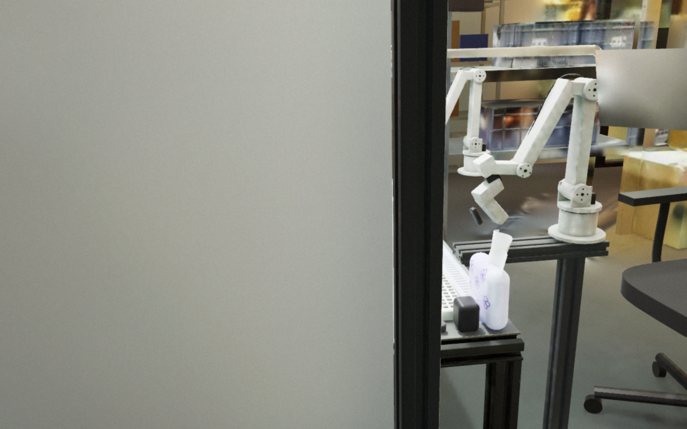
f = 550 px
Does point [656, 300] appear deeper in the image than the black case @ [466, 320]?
yes
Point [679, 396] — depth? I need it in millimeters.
1668 mm
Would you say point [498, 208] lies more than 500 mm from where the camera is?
yes
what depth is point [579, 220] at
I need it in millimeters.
1066 mm
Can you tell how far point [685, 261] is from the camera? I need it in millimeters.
1746 mm
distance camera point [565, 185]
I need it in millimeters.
1081 mm
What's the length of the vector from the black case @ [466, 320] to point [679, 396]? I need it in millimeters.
1268 mm
